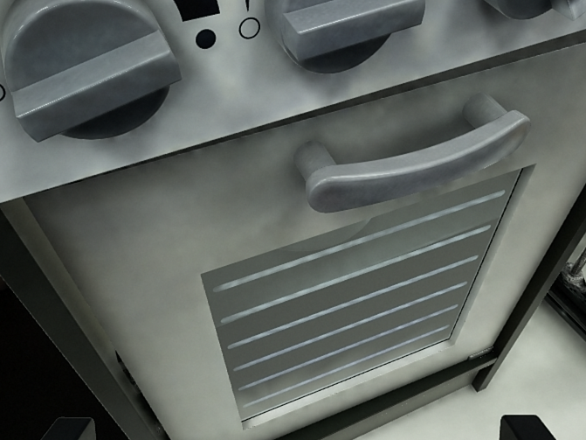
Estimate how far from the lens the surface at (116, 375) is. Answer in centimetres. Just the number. 27
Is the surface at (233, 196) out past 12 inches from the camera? No.
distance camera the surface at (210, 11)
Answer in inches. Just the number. 6
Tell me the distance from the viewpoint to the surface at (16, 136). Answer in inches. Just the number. 6
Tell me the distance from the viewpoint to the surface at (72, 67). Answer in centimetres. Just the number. 13
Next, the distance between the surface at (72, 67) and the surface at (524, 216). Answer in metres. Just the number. 0.28
